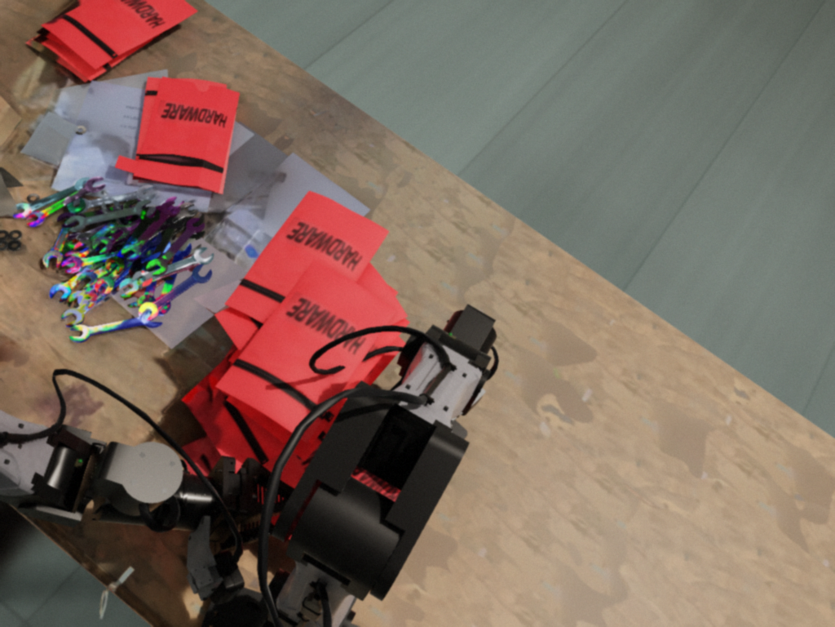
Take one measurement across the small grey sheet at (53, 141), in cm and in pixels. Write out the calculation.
True size ≈ 5.3 cm
Edge pixels: (34, 131), (67, 149)
Size in pixels = √((67 - 34)² + (149 - 131)²) = 38 px
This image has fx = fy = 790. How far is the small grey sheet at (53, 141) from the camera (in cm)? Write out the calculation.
Distance = focal length × true size / size in pixels = 790 × 5.3 / 38 = 110.2 cm
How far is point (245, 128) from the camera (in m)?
1.221
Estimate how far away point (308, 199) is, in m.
1.021
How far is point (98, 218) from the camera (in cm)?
107.0
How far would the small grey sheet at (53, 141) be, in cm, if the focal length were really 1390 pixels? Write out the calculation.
Distance = focal length × true size / size in pixels = 1390 × 5.3 / 38 = 193.9 cm
